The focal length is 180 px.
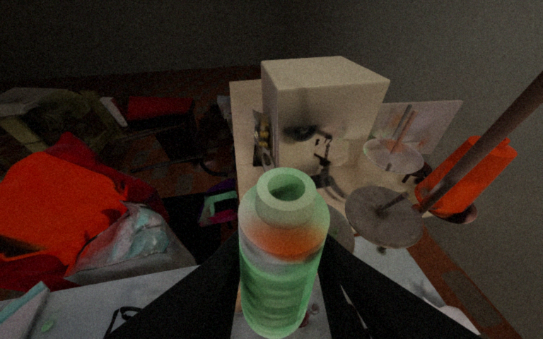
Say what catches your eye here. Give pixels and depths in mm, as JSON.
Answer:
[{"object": "black looped strip", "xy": [124, 309], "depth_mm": 316}, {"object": "grey thread stand", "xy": [389, 228], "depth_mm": 270}, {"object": "light green thread cone", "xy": [295, 231], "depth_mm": 67}]

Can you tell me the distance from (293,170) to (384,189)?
0.307m

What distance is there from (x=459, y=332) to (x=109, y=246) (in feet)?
2.305

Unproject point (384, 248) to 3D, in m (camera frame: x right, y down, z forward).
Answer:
(0.254, 0.178, 0.411)

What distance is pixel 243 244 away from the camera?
0.076 m

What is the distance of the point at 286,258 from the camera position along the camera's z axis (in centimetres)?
6.6

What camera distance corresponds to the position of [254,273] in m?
0.080

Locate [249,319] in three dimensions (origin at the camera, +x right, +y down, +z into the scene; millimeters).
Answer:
(-15, 104, 127)

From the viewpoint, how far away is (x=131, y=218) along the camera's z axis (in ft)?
1.777

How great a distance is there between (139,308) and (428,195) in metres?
0.486

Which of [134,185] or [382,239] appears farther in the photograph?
[134,185]

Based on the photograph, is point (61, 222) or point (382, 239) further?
point (61, 222)

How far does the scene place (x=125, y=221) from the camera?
543 mm

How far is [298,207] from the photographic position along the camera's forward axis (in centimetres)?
6.2

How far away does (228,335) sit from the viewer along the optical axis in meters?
0.082

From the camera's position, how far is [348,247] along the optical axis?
0.252m

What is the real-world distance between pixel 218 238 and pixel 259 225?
31.06 inches

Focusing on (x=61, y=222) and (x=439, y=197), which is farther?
(x=61, y=222)
